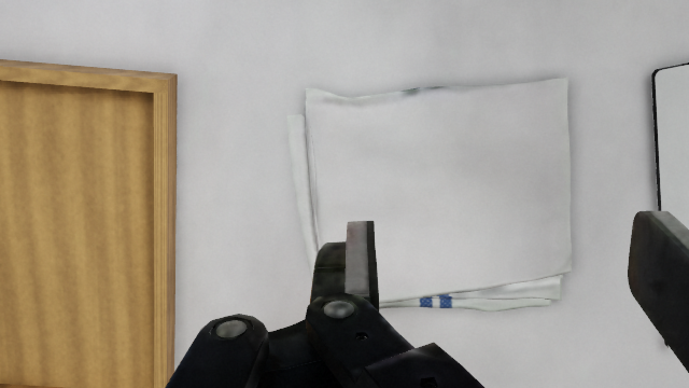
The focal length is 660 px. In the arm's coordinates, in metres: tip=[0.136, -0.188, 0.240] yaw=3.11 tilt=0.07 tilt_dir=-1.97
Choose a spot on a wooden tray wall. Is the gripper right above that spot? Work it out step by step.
Wooden tray wall: at (168, 176)
Going straight down, the gripper lands at: (397, 87)
Gap right in the picture ~ -0.142 m
Gap up in the picture ~ -0.043 m
Picture right, in the arm's axes = (cos(yaw), sin(yaw)) = (cos(3.11), sin(3.11)) = (-1.000, 0.032)
Picture up, in the arm's axes = (-sin(yaw), cos(yaw)) = (-0.032, -1.000)
Move = gap right * picture right + gap up * picture up = -0.142 * (-1.000, 0.032) + (-0.043) * (-0.032, -1.000) = (0.143, 0.038) m
Goal = tip + move = (0.136, -0.188) + (0.143, 0.038) = (0.279, -0.150) m
Distance to move = sqrt(0.143**2 + 0.038**2) = 0.148 m
Lined up (within 0.02 m)? 0.148 >= 0.02, so no
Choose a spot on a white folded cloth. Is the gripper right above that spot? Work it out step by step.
White folded cloth: at (461, 218)
Going straight down, the gripper lands at: (397, 87)
Gap right in the picture ~ 0.040 m
Gap up in the picture ~ -0.086 m
Picture right, in the arm's axes = (cos(yaw), sin(yaw)) = (cos(3.11), sin(3.11)) = (-1.000, 0.032)
Picture up, in the arm's axes = (-sin(yaw), cos(yaw)) = (-0.032, -1.000)
Move = gap right * picture right + gap up * picture up = 0.040 * (-1.000, 0.032) + (-0.086) * (-0.032, -1.000) = (-0.037, 0.087) m
Goal = tip + move = (0.136, -0.188) + (-0.037, 0.087) = (0.099, -0.101) m
Distance to move = sqrt((-0.037)**2 + 0.087**2) = 0.095 m
Lined up (within 0.02 m)? 0.095 >= 0.02, so no
